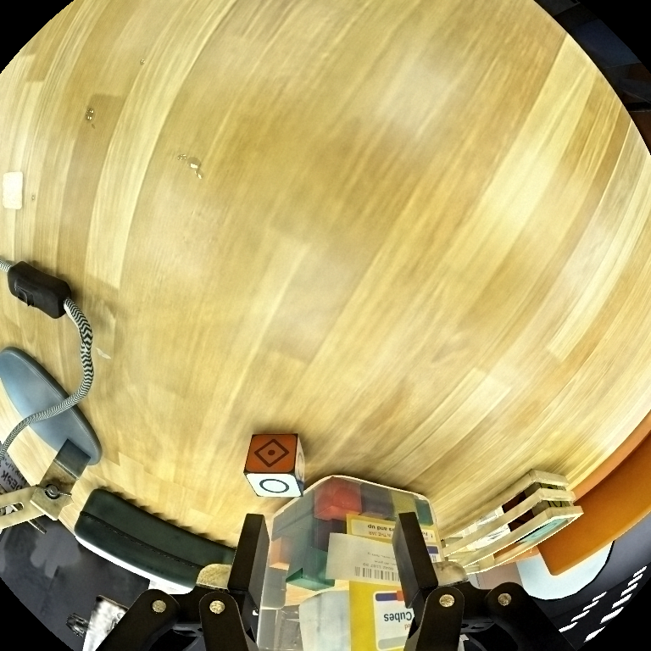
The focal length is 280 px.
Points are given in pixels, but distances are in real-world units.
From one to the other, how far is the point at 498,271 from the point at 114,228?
18.3 cm

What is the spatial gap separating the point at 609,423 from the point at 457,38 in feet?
1.187

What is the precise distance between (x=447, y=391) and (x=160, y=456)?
0.710 ft

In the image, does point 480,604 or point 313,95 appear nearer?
point 480,604

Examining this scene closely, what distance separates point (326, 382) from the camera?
14.4cm

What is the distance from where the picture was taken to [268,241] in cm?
11.0

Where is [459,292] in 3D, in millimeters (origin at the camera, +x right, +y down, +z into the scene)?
(61, -15, 120)

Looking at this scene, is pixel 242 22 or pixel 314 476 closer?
pixel 242 22

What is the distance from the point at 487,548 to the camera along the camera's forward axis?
190 mm

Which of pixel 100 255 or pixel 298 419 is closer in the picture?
pixel 100 255

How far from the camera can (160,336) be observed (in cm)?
13.1

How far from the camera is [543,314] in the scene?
4.90 inches

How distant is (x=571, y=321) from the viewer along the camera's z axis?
0.126 metres

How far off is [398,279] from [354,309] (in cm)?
2.3

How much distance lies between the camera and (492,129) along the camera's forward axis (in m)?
0.084

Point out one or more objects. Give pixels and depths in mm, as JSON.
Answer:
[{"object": "dark green case", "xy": [171, 548], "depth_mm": 230}, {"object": "cube", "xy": [282, 461], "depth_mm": 144}, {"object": "wooden box", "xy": [539, 509], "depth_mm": 171}, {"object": "black inline lamp switch", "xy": [22, 280], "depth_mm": 96}, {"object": "desk lamp", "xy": [69, 442], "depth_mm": 174}]

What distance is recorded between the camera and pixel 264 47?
70 mm

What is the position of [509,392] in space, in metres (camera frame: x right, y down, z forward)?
(0.116, 0.042, 0.150)
